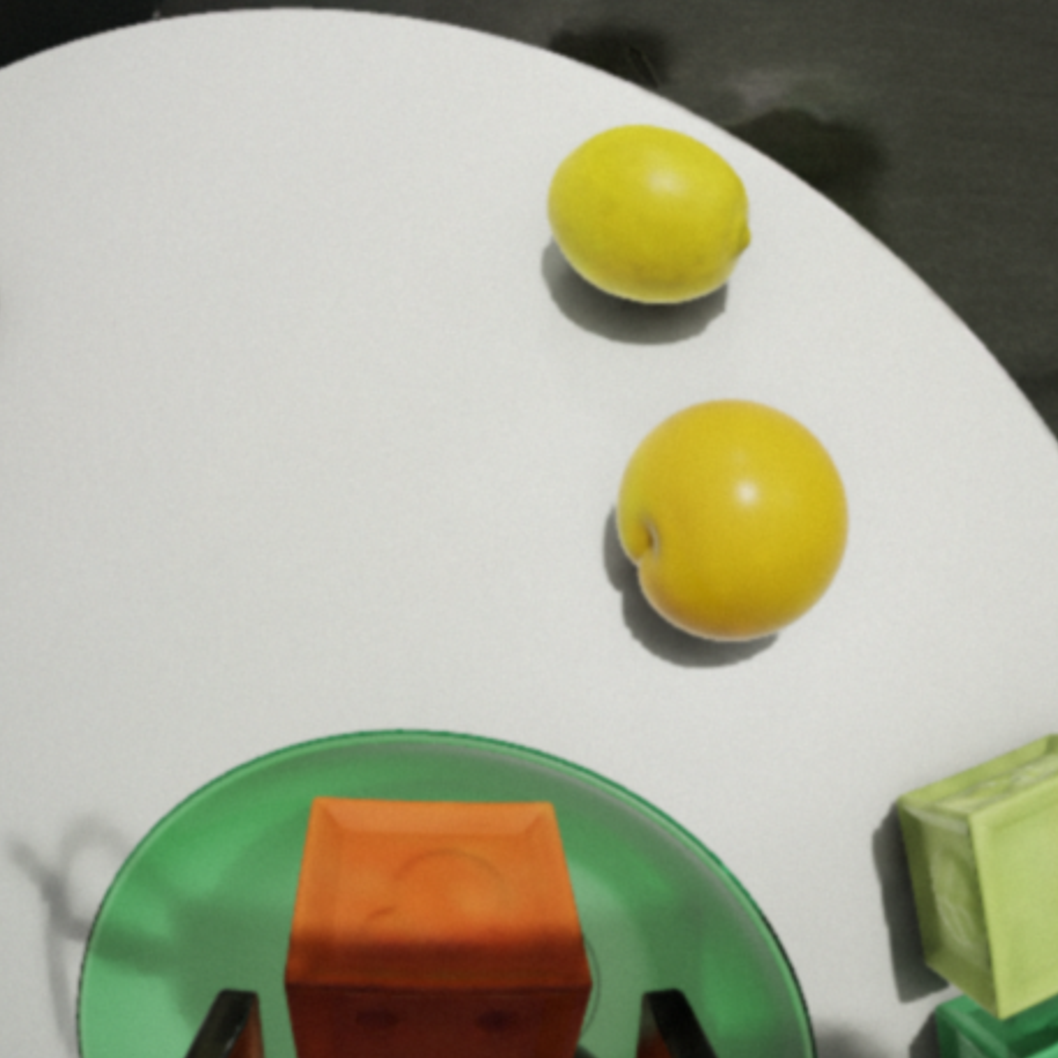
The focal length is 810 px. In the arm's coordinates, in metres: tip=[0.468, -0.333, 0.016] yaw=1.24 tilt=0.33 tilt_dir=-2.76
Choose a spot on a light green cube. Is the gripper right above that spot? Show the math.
Light green cube: at (1040, 908)
Where the gripper would land: (451, 1013)
Gap right in the image ≈ 0.131 m
Gap up in the image ≈ 0.001 m
Image right, in the arm's axes = (cos(yaw), sin(yaw)) = (cos(1.24), sin(1.24)) = (0.325, 0.946)
Image up, in the arm's axes = (-sin(yaw), cos(yaw)) = (-0.946, 0.325)
Move = gap right · image right + gap up · image up = 0.131 · (0.325, 0.946) + 0.001 · (-0.946, 0.325) = (0.042, 0.124) m
Goal = tip + move = (0.468, -0.333) + (0.042, 0.124) = (0.510, -0.209) m
Length of the move = √(0.042² + 0.124²) = 0.131 m
Lined up (within 0.02 m)? 0.131 ≥ 0.02, so no
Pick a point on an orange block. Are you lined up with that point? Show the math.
Orange block: at (378, 957)
Where the gripper would land: (451, 1013)
Gap right in the image ≈ -0.012 m
Gap up in the image ≈ 0.012 m
Image right, in the arm's axes = (cos(yaw), sin(yaw)) = (cos(1.24), sin(1.24)) = (0.325, 0.946)
Image up, in the arm's axes = (-sin(yaw), cos(yaw)) = (-0.946, 0.325)
Move = gap right · image right + gap up · image up = -0.012 · (0.325, 0.946) + 0.012 · (-0.946, 0.325) = (-0.015, -0.007) m
Goal = tip + move = (0.468, -0.333) + (-0.015, -0.007) = (0.453, -0.340) m
Length of the move = √((-0.015)² + (-0.007)²) = 0.017 m
Lined up (within 0.02 m)? 0.017 < 0.02, so yes
